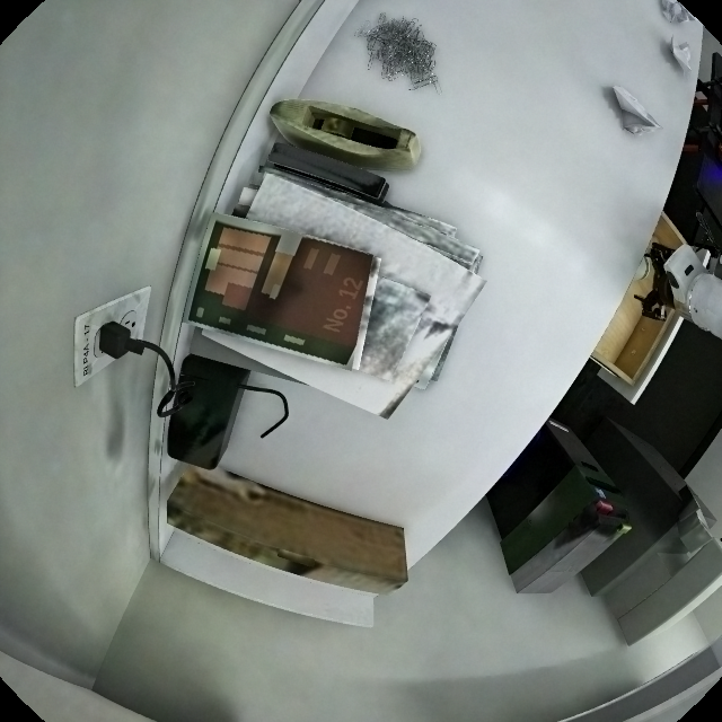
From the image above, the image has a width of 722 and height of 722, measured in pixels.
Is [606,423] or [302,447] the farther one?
[606,423]

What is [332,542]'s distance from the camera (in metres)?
0.549

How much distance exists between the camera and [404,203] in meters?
0.401

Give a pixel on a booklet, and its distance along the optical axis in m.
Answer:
[275,283], 0.340 m

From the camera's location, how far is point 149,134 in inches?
6.97

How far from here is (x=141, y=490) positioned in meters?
0.468

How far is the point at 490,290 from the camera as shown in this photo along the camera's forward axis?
0.445 m

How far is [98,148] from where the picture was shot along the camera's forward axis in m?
0.136

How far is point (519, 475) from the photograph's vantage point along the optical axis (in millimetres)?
1352

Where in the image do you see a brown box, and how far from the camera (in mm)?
[253, 526], 509 mm

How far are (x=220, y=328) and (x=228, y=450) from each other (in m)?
0.305

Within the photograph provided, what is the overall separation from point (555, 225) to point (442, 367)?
280 millimetres

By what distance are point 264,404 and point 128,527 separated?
1.154 feet

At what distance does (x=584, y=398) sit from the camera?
1.488m

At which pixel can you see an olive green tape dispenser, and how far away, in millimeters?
(384,153), 329 millimeters

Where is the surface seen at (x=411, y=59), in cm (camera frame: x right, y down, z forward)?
(6.8, -40.7, 31.1)

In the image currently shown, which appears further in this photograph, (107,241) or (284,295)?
(284,295)

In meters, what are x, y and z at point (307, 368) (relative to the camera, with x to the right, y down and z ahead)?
(-0.066, 0.009, 0.402)

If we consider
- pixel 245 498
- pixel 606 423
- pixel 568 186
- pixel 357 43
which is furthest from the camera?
pixel 606 423

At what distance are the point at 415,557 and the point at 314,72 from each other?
970 mm
